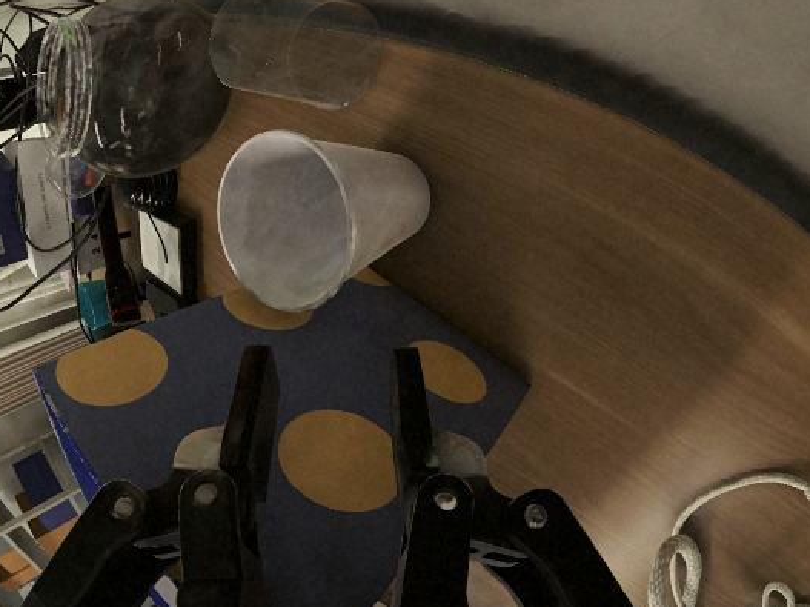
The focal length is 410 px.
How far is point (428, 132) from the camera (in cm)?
24.1
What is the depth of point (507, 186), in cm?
22.3
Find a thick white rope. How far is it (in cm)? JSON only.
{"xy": [655, 583], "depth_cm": 17.3}
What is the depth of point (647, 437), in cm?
21.0
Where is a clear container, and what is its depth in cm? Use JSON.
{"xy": [328, 34], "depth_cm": 20.4}
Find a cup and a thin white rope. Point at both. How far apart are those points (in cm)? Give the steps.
Cup: at (354, 203), depth ≈ 17.4 cm
Thin white rope: at (726, 486), depth ≈ 17.3 cm
Difference in the image plane ≈ 29.2 cm
Depth difference = 17.4 - 17.3 = 0.1 cm
Total distance = sqrt(difference in the image plane^2 + depth difference^2) = sqrt(29.2^2 + 0.1^2) = 29.2 cm
